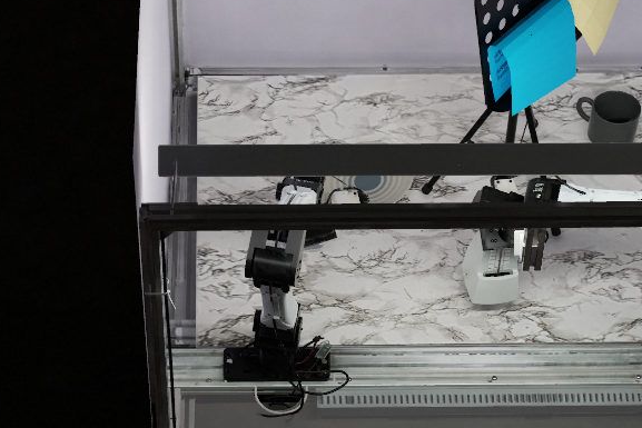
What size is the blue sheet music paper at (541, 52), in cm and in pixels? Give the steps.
True span: about 20.1 cm
Opposite edges: (493, 92), (575, 25)
Apparent span = sqrt((575 - 493)^2 + (92 - 25)^2) = 106 px
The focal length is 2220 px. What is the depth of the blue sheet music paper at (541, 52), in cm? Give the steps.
Distance from the camera = focal length * true span / apparent span = 2220 * 20.1 / 106 = 421.0 cm
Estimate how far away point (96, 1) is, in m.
5.899
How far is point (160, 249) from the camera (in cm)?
351.9
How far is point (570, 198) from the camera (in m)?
3.922
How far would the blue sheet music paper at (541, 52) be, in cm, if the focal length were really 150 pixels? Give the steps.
Distance from the camera = focal length * true span / apparent span = 150 * 20.1 / 106 = 28.4 cm
